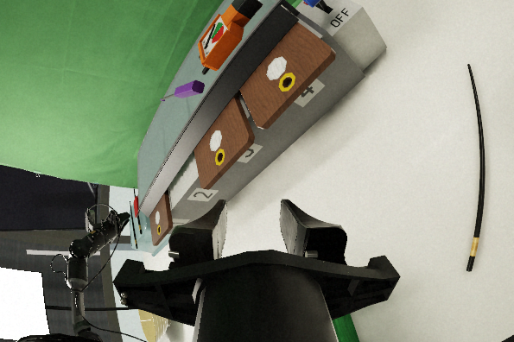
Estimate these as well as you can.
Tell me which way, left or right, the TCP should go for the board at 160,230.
left
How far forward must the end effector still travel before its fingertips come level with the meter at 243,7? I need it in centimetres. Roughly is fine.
14
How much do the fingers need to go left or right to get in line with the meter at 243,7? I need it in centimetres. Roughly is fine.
left: 1
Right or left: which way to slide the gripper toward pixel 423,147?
right
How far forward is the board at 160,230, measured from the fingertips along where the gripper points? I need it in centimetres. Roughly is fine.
22
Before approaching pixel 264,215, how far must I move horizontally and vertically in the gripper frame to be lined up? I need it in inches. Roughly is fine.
right: 1; down: 4
